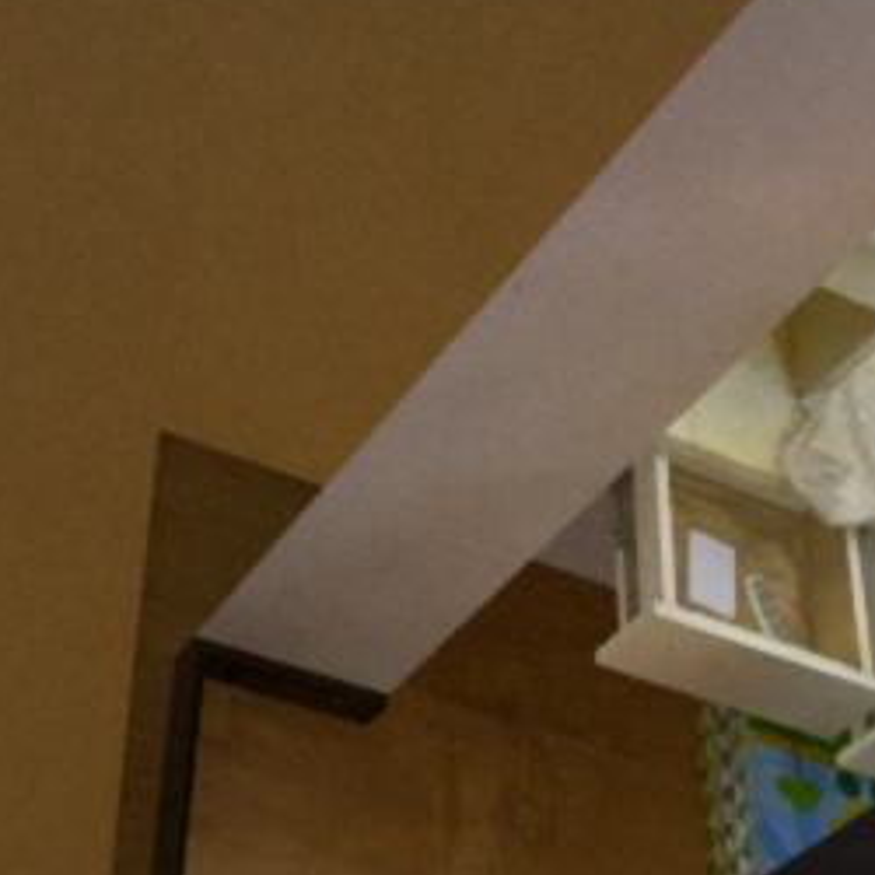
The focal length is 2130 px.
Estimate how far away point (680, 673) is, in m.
2.60
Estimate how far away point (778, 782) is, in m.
3.41
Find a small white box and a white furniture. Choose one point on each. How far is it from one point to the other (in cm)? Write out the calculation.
Small white box: pixel (708, 575), depth ≈ 268.8 cm
White furniture: pixel (785, 540), depth ≈ 282.3 cm
Offset in the image plane ≈ 12.3 cm
Depth offset = 282.3 - 268.8 = 13.5 cm
Straight-line distance = √(offset in the image plane² + depth offset²) = √(12.3² + 13.5²) = 18.3 cm
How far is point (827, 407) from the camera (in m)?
2.78
